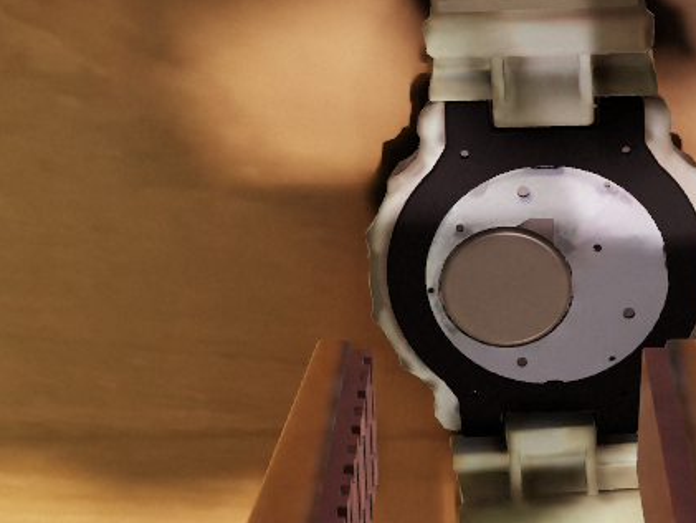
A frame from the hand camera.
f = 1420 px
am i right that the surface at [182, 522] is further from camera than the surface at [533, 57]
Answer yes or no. yes
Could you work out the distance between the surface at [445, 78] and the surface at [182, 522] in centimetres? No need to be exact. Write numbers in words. ten centimetres
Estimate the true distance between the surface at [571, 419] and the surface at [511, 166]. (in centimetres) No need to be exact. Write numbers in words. four centimetres
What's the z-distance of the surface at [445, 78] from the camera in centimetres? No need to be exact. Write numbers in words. nineteen centimetres
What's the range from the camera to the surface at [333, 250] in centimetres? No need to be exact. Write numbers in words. twenty-three centimetres
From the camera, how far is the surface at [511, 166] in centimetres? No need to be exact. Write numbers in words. twenty centimetres
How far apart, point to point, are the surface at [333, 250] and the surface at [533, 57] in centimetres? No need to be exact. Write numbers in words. five centimetres
